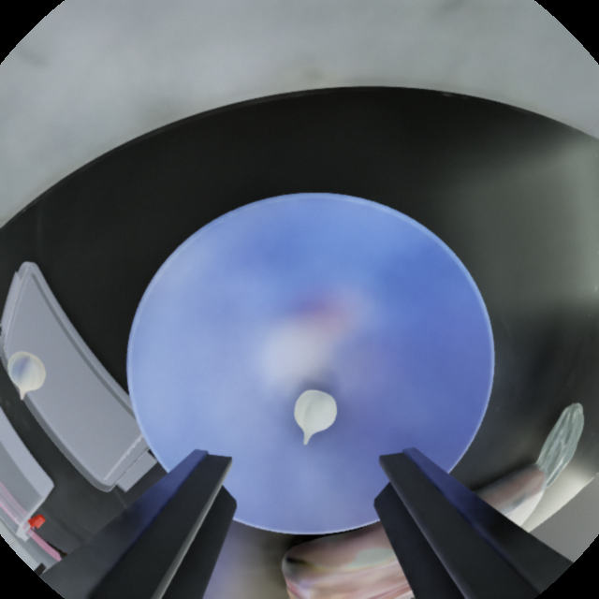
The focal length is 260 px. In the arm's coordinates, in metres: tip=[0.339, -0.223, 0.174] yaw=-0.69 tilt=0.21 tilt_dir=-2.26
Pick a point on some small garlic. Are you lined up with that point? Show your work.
Small garlic: pixel (313, 404)
Spot straight below the gripper: (302, 378)
Error right in the picture ≈ 0.004 m
Error up in the picture ≈ -0.007 m
Picture right, in the arm's axes = (cos(yaw), sin(yaw)) = (cos(-0.69), sin(-0.69)) = (0.771, -0.637)
Picture up, in the arm's axes = (-sin(yaw), cos(yaw)) = (0.637, 0.771)
Move = error right · picture right + error up · picture up = 0.004 · (0.771, -0.637) + (-0.007) · (0.637, 0.771) = (-0.001, -0.008) m
New position = tip + move = (0.339, -0.223) + (-0.001, -0.008) = (0.338, -0.231) m
Length of the move = √((-0.001)² + (-0.008)²) = 0.008 m
Lined up (within 0.02 m)? 0.008 < 0.02, so yes
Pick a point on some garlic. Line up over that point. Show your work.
Garlic: pixel (29, 376)
Spot straight below the gripper: (302, 378)
Error right in the picture ≈ -0.224 m
Error up in the picture ≈ -0.014 m
Picture right, in the arm's axes = (cos(yaw), sin(yaw)) = (cos(-0.69), sin(-0.69)) = (0.771, -0.637)
Picture up, in the arm's axes = (-sin(yaw), cos(yaw)) = (0.637, 0.771)
Move = error right · picture right + error up · picture up = -0.224 · (0.771, -0.637) + (-0.014) · (0.637, 0.771) = (-0.182, 0.132) m
New position = tip + move = (0.339, -0.223) + (-0.182, 0.132) = (0.157, -0.091) m
Length of the move = √((-0.182)² + 0.132²) = 0.225 m
Lined up before the move (within 0.02 m)? 0.225 ≥ 0.02, so no
